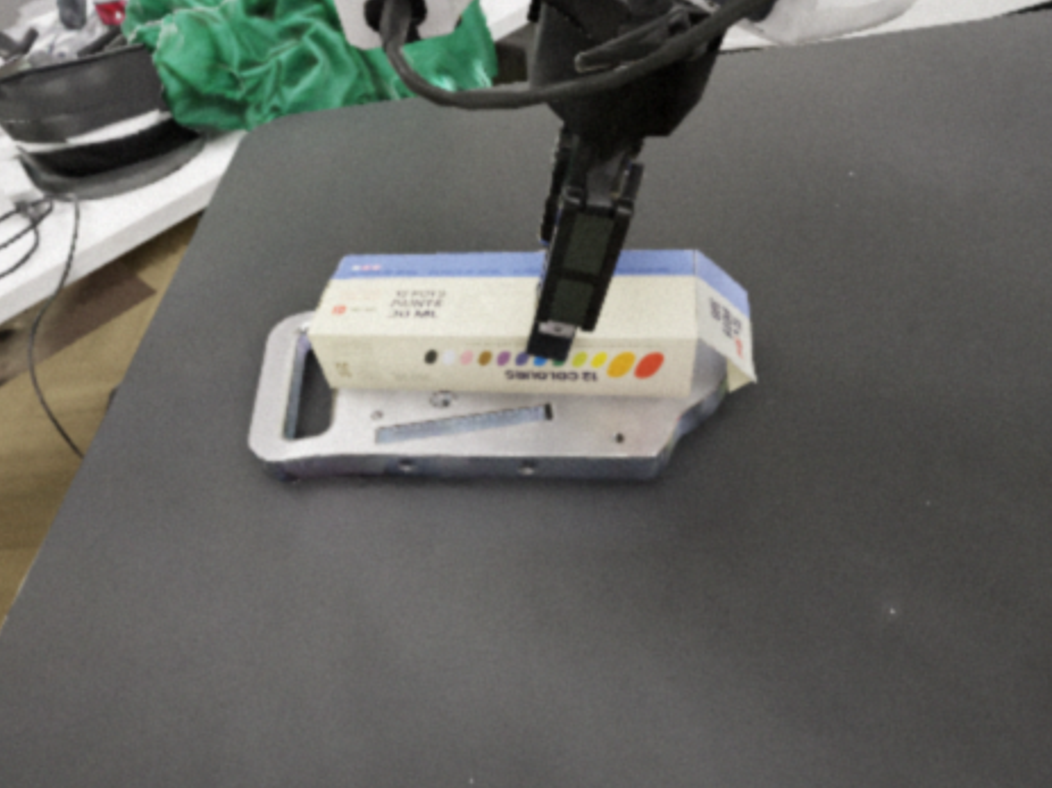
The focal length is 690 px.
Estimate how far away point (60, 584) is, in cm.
37.3
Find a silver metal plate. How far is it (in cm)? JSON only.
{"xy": [416, 443], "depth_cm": 37.3}
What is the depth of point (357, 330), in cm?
37.5
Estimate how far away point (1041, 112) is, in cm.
52.7
